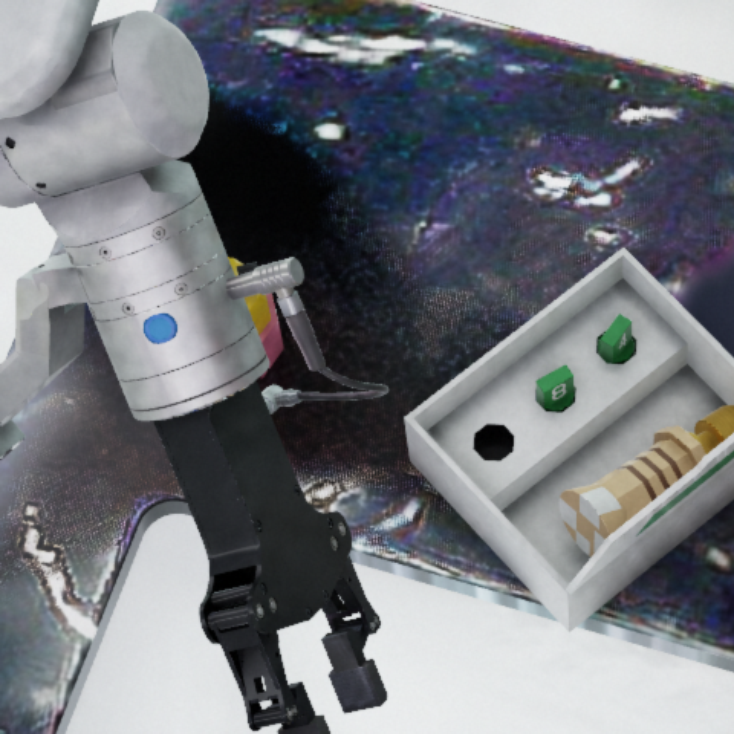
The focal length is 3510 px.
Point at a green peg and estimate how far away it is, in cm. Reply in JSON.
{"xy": [554, 383], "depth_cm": 154.7}
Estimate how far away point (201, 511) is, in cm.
136.3
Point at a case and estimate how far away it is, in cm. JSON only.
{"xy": [505, 490], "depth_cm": 154.6}
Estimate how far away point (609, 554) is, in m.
1.444
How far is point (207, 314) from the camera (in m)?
1.337
